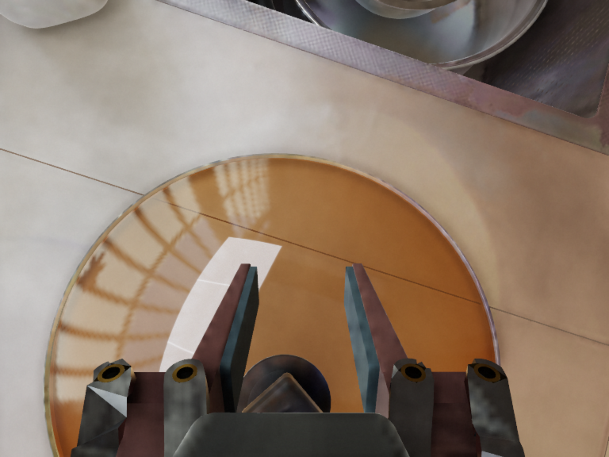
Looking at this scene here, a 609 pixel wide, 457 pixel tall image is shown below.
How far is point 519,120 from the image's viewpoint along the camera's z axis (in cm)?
27.2

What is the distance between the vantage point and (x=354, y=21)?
0.47 metres

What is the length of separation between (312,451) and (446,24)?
58.0cm

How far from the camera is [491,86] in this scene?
27.2 cm

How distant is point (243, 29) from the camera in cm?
26.2

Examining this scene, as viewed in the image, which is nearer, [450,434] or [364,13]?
[450,434]

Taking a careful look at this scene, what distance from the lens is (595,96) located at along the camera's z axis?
11.21 inches

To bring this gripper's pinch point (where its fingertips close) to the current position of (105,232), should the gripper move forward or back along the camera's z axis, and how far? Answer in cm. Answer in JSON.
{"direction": "forward", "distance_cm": 8.4}

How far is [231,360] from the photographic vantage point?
98 millimetres

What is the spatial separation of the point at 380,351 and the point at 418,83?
23.3 cm

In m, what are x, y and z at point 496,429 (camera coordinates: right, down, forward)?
(0.041, 0.043, 0.074)

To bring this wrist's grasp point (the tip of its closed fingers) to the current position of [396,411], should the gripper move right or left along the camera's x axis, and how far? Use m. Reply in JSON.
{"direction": "right", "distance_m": 0.022}

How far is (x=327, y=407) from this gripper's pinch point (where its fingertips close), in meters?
0.09

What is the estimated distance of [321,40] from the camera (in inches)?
10.45

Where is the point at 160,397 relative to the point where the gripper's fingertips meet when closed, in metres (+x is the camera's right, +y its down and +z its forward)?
(-0.034, 0.016, -0.070)

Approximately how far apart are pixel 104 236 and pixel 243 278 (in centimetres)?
15.2

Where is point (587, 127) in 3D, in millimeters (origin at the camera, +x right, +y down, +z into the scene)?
(226, -81, 275)

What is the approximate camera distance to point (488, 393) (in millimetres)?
81

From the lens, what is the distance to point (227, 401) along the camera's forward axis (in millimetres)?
101

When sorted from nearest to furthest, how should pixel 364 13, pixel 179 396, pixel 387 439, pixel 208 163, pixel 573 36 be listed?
pixel 387 439
pixel 179 396
pixel 208 163
pixel 573 36
pixel 364 13

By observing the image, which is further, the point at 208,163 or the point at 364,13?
the point at 364,13

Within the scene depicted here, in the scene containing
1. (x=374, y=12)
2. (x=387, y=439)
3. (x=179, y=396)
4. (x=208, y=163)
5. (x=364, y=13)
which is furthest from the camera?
(x=364, y=13)

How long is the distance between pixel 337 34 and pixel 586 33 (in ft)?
0.79

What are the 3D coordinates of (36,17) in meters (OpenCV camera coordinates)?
(-0.182, -0.143, 0.235)

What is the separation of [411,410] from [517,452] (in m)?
0.02

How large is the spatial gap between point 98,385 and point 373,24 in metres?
0.53

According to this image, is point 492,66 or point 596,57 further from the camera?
point 492,66
